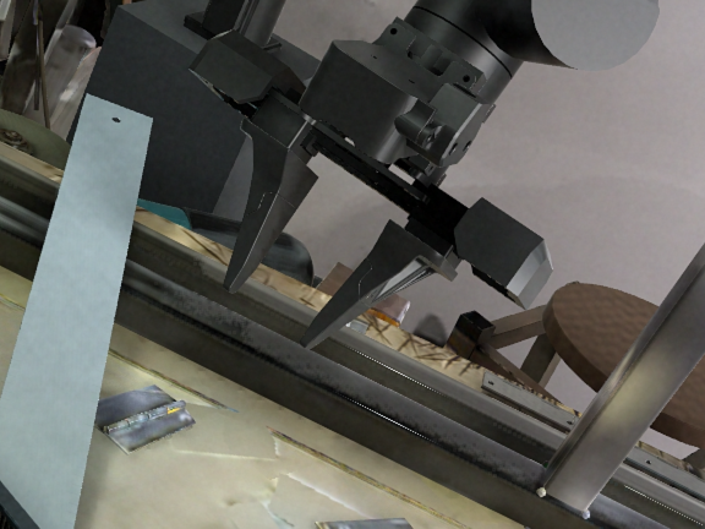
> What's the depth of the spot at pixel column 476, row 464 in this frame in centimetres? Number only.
66.7
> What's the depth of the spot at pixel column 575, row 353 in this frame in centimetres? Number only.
130.5
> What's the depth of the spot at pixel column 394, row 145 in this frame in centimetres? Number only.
56.5
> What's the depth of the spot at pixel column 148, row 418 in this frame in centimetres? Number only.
62.0
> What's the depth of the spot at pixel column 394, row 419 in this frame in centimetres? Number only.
66.8
